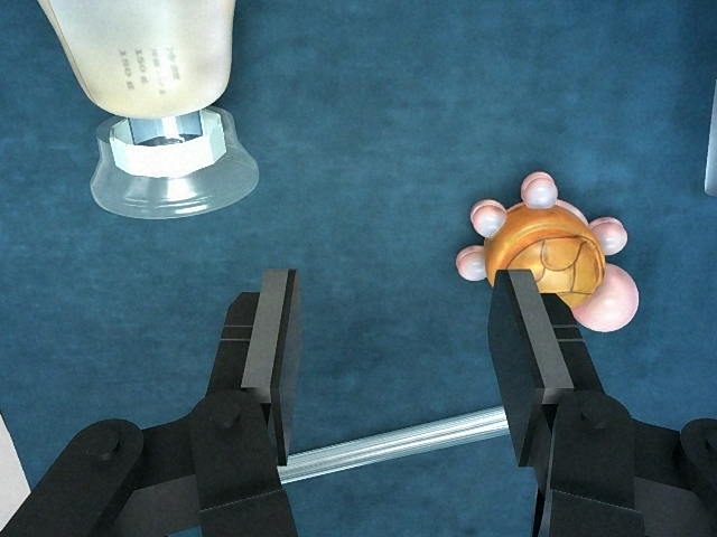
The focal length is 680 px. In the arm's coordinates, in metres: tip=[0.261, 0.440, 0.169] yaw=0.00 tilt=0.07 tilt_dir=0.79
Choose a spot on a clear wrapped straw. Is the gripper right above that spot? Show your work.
Clear wrapped straw: pixel (482, 423)
Spot straight below the gripper: (363, 98)
Gap right in the picture ≈ 0.060 m
Gap up in the picture ≈ -0.172 m
Picture right, in the arm's axes = (cos(yaw), sin(yaw)) = (cos(0.00), sin(0.00)) = (1.000, 0.000)
Picture up, in the arm's axes = (-sin(yaw), cos(yaw)) = (0.000, 1.000)
Move = gap right × picture right + gap up × picture up = 0.060 × (1.000, 0.000) + (-0.172) × (0.000, 1.000) = (0.060, -0.172) m
Goal = tip + move = (0.261, 0.440) + (0.060, -0.172) = (0.321, 0.268) m
Length of the move = √(0.060² + (-0.172)²) = 0.182 m
Lined up (within 0.02 m)? 0.182 ≥ 0.02, so no
